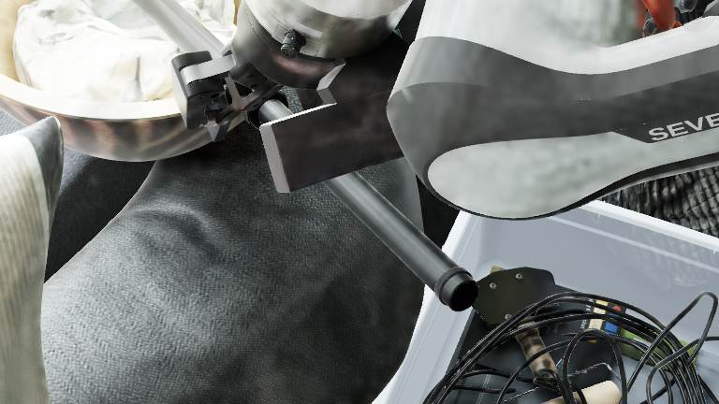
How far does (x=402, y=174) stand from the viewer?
1002 mm

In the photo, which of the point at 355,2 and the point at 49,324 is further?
the point at 49,324

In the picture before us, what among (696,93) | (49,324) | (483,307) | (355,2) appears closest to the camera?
(696,93)

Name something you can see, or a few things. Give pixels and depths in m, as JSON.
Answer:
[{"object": "black cables", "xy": [656, 341], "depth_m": 1.060}, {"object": "black rod", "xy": [441, 281], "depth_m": 0.547}]

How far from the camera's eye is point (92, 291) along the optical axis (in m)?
0.827

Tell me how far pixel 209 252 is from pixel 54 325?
130 mm

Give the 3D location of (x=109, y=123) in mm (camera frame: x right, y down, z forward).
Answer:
(-169, -53, 747)

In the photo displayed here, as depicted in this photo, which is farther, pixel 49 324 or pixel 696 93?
pixel 49 324

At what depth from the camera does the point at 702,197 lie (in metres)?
1.216

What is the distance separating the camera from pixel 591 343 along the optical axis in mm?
1201

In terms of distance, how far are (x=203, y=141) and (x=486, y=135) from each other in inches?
17.55

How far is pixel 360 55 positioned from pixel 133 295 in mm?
343

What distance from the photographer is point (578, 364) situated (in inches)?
46.69

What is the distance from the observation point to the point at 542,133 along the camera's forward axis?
1.383 feet

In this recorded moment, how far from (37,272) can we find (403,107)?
30.9cm

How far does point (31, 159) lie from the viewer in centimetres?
68.2

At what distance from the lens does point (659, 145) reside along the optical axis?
1.373ft

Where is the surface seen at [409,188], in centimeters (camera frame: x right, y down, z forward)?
(4.6, -1.3, 102.0)
